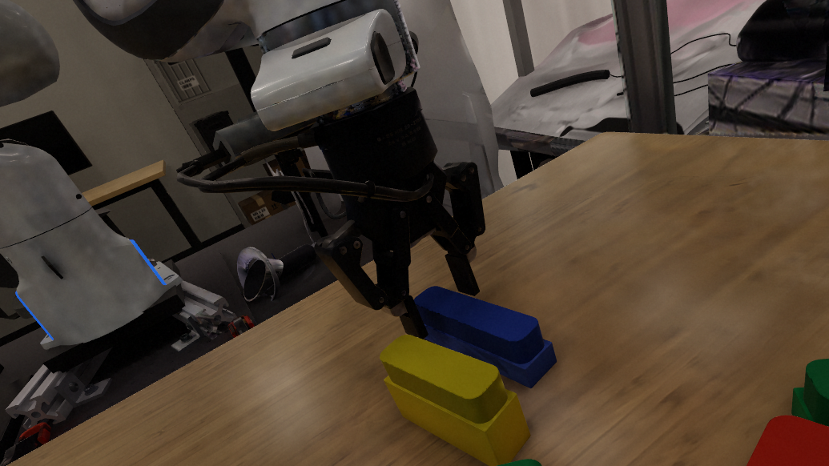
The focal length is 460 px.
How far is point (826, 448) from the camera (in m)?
0.173
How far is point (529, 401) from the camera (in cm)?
31.6
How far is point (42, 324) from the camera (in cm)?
60.7
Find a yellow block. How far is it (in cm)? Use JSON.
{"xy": [453, 404], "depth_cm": 26.9}
